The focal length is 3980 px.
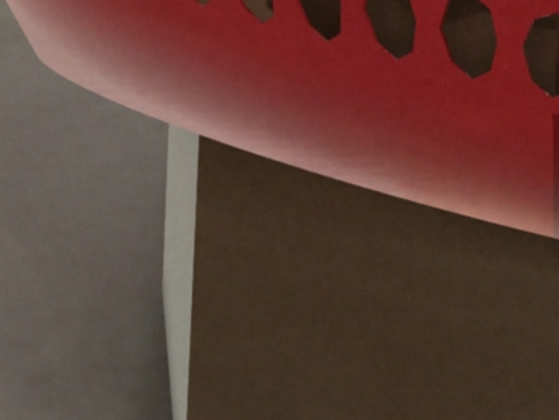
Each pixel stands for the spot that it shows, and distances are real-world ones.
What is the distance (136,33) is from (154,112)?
0.019m

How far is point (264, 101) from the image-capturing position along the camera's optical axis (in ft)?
2.092

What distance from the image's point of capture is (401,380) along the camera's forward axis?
68.9 cm

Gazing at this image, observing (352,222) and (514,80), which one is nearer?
(514,80)

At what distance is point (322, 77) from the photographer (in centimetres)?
62.4

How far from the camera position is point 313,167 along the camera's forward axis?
2.103 ft

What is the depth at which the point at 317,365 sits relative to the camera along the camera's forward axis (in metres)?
0.702

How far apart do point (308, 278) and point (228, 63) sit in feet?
0.224

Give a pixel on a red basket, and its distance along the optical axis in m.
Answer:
(301,104), 0.632 m

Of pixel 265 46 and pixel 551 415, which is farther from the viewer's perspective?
pixel 551 415

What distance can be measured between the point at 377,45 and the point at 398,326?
86 mm

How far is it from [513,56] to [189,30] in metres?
0.065

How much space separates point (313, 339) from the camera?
70.0 cm

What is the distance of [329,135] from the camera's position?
0.633 metres

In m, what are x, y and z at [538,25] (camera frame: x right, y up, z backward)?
(0.040, 0.028, -0.607)

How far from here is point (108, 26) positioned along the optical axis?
0.661m

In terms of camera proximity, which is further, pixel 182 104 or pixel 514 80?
pixel 182 104

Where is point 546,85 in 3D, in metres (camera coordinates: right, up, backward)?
(0.041, 0.019, -0.613)
